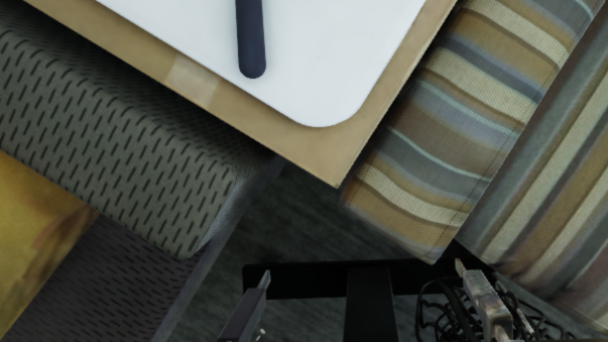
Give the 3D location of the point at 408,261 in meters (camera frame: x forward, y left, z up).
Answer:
(1.093, -0.216, -0.185)

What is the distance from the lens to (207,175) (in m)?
0.568

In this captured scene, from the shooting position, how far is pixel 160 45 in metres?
0.539

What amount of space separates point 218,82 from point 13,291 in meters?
0.365

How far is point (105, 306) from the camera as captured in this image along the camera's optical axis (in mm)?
783

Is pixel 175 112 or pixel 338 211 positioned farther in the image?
pixel 338 211

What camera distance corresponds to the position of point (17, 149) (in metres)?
0.584

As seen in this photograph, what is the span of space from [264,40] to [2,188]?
1.291 ft

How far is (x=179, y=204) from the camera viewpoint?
1.887 ft

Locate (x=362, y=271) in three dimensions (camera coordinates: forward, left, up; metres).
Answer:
(1.072, -0.118, -0.200)

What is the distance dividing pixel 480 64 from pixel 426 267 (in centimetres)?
64.9

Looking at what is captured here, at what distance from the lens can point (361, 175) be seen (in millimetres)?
564

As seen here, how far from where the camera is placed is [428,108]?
1.741ft

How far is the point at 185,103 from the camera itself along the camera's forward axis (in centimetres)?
74.9

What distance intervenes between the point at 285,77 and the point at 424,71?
151 millimetres

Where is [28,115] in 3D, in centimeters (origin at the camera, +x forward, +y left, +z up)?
(57.8, 27.5, 5.7)

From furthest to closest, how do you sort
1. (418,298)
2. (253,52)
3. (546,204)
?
1. (546,204)
2. (418,298)
3. (253,52)

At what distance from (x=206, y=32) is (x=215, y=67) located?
31mm

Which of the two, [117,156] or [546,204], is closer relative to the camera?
[117,156]

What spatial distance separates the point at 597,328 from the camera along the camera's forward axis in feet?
2.489

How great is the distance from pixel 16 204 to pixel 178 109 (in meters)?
0.213

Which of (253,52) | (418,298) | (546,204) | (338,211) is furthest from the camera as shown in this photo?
(338,211)

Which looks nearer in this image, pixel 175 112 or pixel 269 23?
pixel 269 23
